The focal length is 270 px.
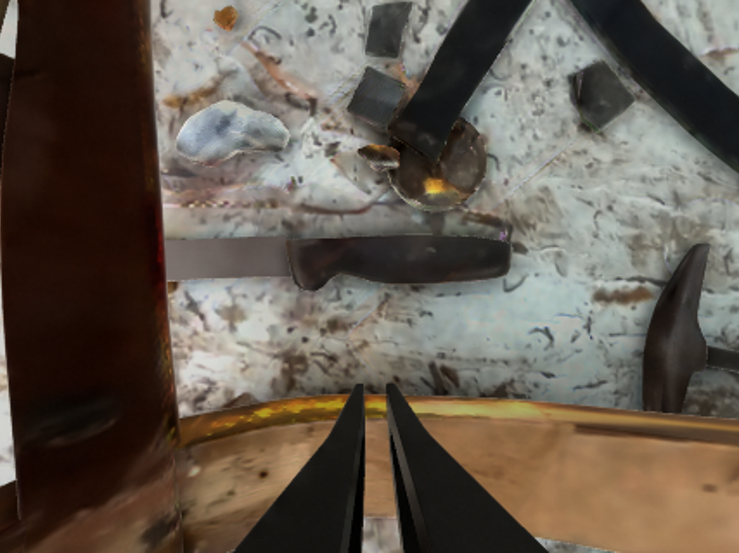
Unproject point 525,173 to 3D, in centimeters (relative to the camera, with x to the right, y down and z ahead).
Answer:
(11.3, -7.5, 19.8)

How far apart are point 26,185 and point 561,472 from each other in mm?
270

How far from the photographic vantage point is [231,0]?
200mm

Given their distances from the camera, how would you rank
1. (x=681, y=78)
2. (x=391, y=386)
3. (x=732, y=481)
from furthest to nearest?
(x=681, y=78)
(x=732, y=481)
(x=391, y=386)

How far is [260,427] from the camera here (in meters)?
0.146

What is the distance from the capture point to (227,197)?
0.196 meters

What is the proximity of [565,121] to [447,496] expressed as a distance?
250mm

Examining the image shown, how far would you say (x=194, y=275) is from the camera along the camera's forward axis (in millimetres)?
190

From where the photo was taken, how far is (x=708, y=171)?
198mm

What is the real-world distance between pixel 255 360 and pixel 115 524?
9.6cm

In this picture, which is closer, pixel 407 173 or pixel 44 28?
pixel 44 28

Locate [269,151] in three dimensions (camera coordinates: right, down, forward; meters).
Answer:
(-0.073, -0.090, 0.193)

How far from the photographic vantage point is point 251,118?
183 millimetres

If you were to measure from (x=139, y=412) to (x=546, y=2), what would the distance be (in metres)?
0.362

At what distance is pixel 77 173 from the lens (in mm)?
112

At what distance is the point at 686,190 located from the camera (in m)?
0.198

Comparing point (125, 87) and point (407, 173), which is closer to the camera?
point (125, 87)
